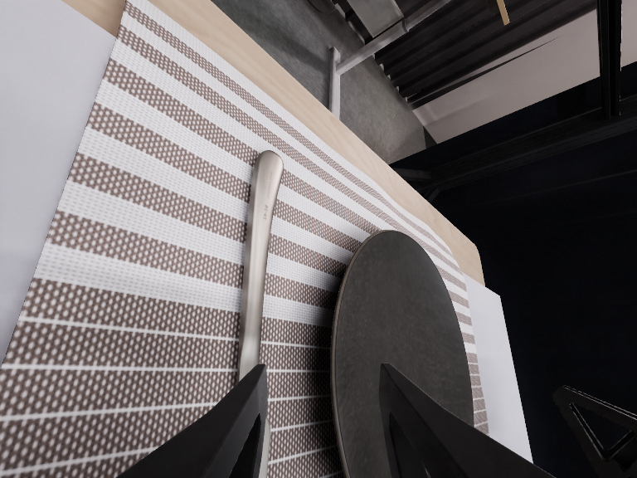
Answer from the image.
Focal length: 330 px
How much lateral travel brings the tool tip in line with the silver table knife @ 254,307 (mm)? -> Left 31 mm.
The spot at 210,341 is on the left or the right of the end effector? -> Left.
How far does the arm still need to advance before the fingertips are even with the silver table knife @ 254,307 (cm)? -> 4.5 cm.
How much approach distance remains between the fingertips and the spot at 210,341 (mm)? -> 29 mm.
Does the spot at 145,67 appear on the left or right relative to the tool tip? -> Left.
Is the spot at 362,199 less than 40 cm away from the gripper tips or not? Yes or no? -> Yes.
